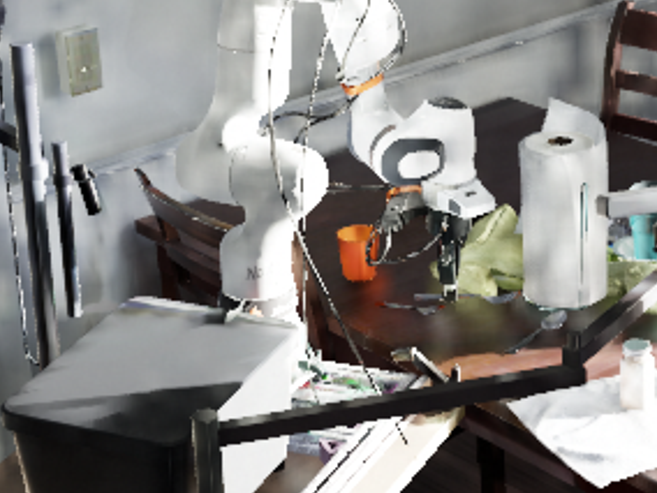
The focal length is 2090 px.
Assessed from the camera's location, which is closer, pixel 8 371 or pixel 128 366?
pixel 128 366

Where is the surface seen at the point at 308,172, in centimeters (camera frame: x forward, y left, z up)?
(311.7, 2.9, 11.1)

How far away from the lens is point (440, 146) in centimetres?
336.8

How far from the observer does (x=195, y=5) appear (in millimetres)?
4035

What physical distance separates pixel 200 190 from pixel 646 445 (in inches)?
30.66

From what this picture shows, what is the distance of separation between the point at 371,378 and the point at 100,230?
40.80 inches

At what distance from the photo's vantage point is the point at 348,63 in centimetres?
330.0

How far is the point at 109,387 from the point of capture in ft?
9.424

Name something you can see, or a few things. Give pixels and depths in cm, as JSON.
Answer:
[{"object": "jar", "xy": [632, 394], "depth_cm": 326.6}, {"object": "paper towel roll", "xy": [570, 137], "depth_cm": 357.0}, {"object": "white sheet", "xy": [586, 447], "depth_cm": 317.4}]

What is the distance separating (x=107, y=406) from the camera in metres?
2.825

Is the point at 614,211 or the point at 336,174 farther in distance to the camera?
the point at 336,174

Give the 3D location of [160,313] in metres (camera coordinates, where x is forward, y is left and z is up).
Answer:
(3.076, 0.248, -0.099)

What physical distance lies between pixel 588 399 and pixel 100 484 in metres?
0.878

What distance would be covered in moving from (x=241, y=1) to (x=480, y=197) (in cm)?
56.7

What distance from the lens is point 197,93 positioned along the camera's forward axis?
13.453 ft

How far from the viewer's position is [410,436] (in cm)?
320.2

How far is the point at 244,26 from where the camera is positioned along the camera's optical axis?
3.097 metres

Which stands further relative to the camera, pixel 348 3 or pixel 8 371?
pixel 8 371
